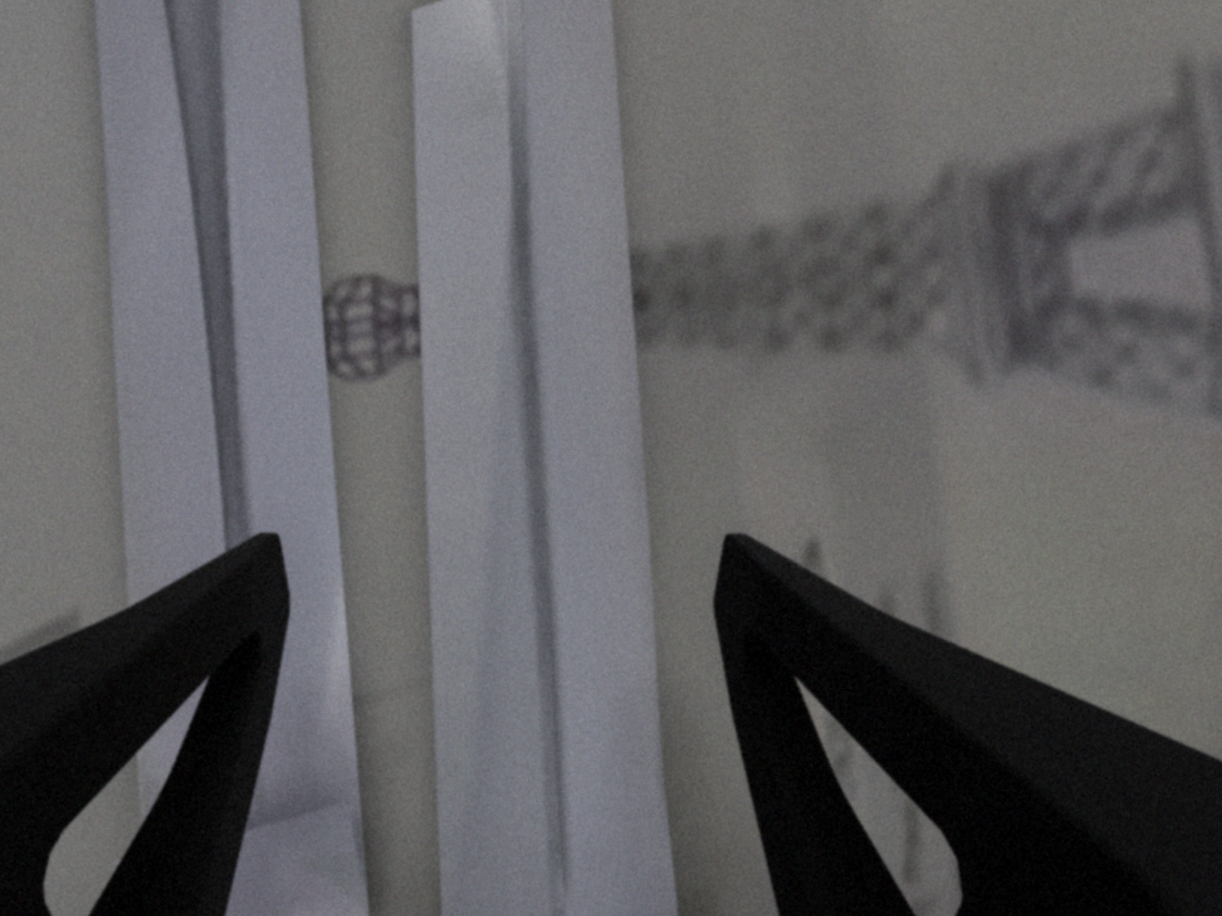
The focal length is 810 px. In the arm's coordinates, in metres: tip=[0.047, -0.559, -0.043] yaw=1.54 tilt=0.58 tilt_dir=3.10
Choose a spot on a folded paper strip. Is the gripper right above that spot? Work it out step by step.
Folded paper strip: at (524, 858)
Spot straight below the gripper: (498, 543)
Gap right in the image ~ 0.006 m
Gap up in the image ~ -0.067 m
Image right, in the arm's axes = (cos(yaw), sin(yaw)) = (cos(1.54), sin(1.54)) = (0.031, 1.000)
Image up, in the arm's axes = (-sin(yaw), cos(yaw)) = (-1.000, 0.031)
Move = gap right * image right + gap up * image up = 0.006 * (0.031, 1.000) + (-0.067) * (-1.000, 0.031) = (0.067, 0.004) m
New position = tip + move = (0.047, -0.559) + (0.067, 0.004) = (0.114, -0.555) m
Length of the move = sqrt(0.067**2 + 0.004**2) = 0.067 m
Lined up (within 0.02 m)? 0.067 >= 0.02, so no
